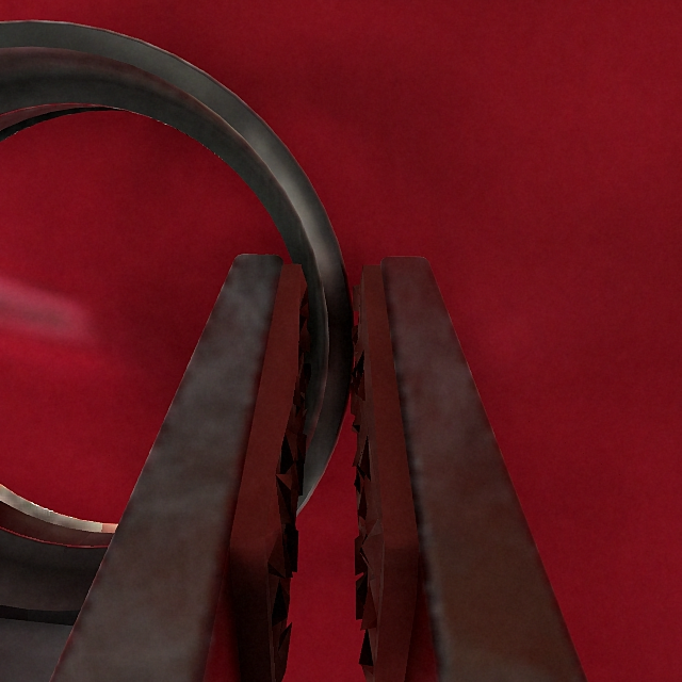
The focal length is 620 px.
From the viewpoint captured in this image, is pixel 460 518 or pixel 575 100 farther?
pixel 575 100

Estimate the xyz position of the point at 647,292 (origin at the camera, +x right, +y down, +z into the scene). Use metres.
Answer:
(0.060, -0.009, 0.120)

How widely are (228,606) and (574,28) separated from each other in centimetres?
12.0

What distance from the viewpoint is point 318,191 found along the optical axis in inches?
4.68

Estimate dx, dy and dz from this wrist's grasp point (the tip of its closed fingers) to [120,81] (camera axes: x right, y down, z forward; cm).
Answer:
(-2.6, -3.0, 0.3)

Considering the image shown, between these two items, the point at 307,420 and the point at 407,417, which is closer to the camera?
the point at 407,417

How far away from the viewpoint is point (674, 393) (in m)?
0.123

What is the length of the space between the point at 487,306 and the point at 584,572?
5.9 cm

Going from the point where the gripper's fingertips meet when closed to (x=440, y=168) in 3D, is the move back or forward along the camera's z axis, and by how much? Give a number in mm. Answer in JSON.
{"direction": "forward", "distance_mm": 45}

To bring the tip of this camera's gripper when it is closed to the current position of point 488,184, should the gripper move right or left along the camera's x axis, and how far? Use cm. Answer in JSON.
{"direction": "right", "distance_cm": 3.0}

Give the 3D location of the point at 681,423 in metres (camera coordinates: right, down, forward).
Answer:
(0.068, 0.017, 0.123)

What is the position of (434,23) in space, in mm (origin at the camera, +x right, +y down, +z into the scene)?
(17, -59, 115)

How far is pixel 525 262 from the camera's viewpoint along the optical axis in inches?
4.72

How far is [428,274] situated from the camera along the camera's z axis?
0.065m

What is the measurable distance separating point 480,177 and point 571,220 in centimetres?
2.0

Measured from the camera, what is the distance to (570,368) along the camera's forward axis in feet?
0.401

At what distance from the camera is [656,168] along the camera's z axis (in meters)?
0.118

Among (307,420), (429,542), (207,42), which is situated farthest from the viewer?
(207,42)

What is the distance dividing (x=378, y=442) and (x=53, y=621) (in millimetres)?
56

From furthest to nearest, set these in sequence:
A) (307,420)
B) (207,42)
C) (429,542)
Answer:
(207,42) > (307,420) > (429,542)

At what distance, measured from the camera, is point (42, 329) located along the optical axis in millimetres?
122

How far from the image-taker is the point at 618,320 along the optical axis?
121 mm

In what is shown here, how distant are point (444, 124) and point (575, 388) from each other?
5.8 cm

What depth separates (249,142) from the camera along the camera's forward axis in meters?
0.068

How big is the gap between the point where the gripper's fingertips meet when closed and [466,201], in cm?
5.8

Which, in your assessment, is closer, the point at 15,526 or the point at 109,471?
the point at 15,526

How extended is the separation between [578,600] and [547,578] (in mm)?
110
